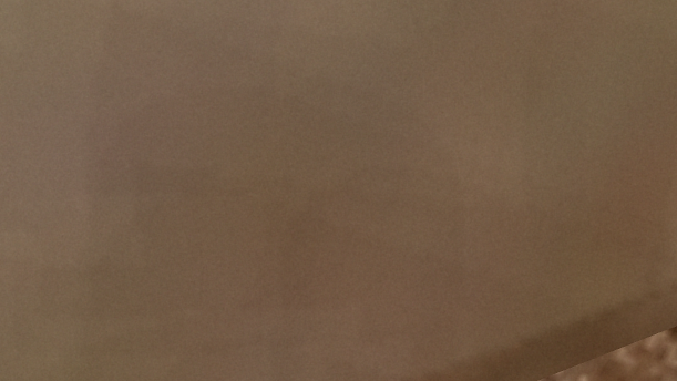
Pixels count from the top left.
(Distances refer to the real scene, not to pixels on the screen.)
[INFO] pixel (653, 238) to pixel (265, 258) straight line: 3 cm
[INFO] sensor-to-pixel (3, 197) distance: 4 cm
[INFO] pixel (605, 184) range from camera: 5 cm
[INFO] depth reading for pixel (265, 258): 4 cm
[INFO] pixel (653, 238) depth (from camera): 6 cm
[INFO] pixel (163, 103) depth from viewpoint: 4 cm
